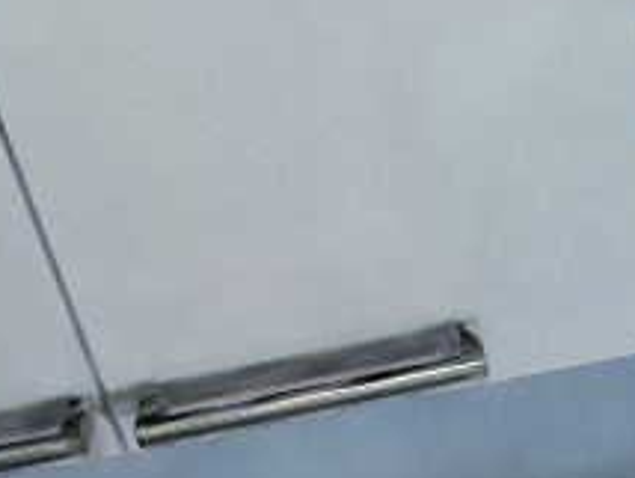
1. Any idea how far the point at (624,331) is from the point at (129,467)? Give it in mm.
598
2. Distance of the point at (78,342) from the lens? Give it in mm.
631
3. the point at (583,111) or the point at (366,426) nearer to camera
point at (583,111)
